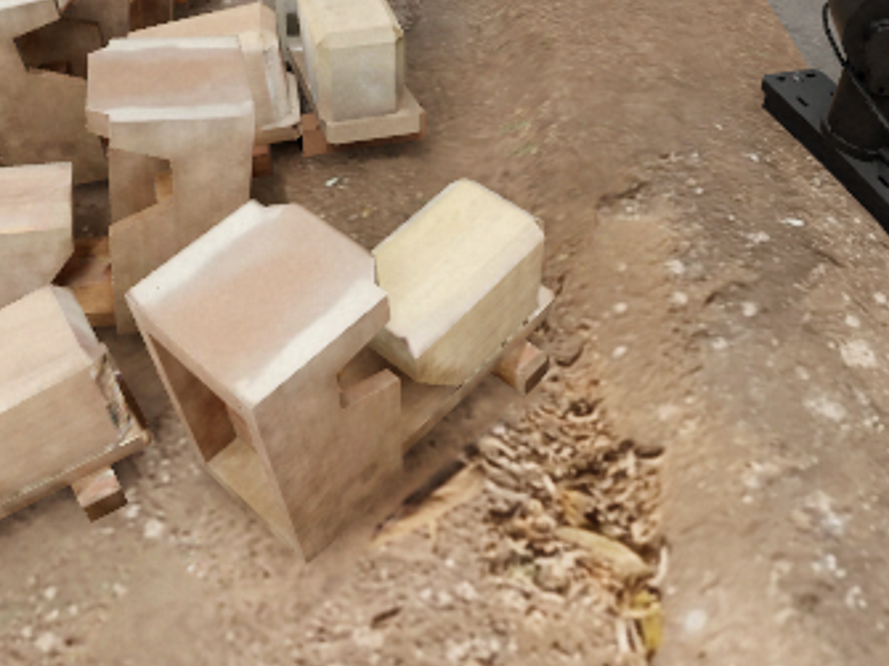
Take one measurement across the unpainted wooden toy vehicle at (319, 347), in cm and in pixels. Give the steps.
Physical size ≈ 23.2 cm
Edge pixels: (193, 445), (509, 201)
Apparent size = √((509 - 193)² + (445 - 201)²) = 399 px
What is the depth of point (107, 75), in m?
0.540
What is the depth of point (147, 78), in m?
0.542
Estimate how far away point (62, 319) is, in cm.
49.1
